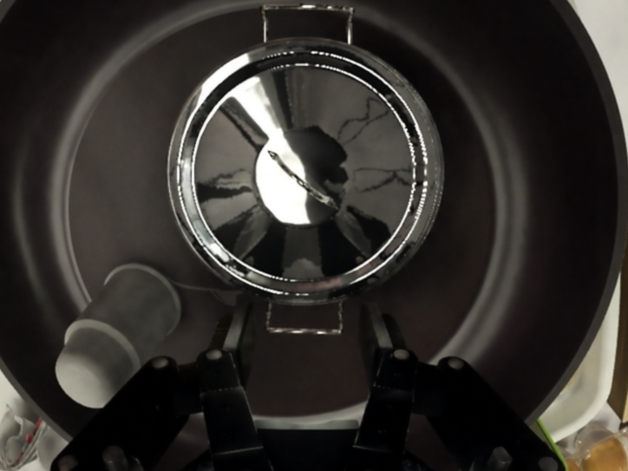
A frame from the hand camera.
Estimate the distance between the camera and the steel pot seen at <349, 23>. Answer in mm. around 117 millimetres
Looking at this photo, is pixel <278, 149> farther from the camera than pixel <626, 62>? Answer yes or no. no
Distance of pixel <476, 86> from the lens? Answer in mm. around 151 millimetres
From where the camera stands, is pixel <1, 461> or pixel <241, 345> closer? pixel <241, 345>
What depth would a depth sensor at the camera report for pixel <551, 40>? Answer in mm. around 109 millimetres
